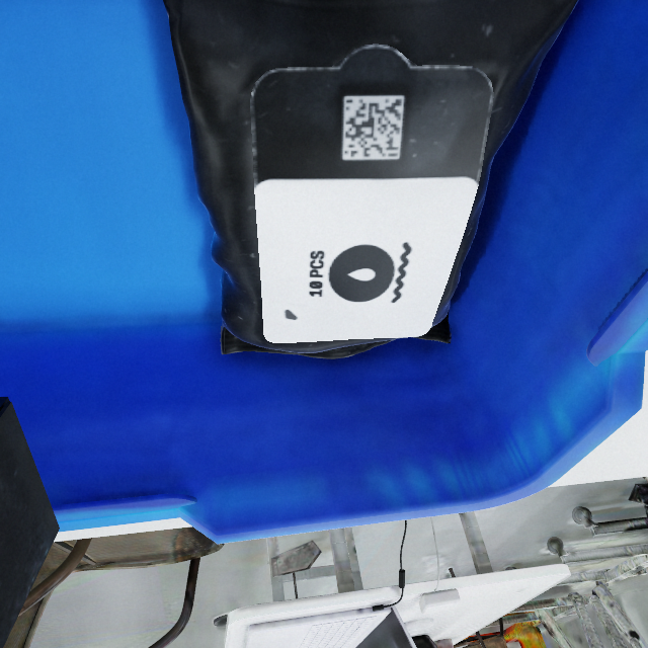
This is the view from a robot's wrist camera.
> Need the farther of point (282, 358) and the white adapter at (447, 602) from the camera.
The white adapter at (447, 602)
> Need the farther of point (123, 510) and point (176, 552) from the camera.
Point (176, 552)
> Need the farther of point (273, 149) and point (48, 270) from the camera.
Point (48, 270)
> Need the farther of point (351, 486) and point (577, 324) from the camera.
Point (351, 486)
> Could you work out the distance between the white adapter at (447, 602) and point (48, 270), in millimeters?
920 millimetres
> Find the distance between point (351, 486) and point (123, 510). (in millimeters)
74 millimetres
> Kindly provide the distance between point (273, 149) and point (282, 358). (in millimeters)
98 millimetres
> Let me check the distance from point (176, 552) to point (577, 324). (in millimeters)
1447 millimetres
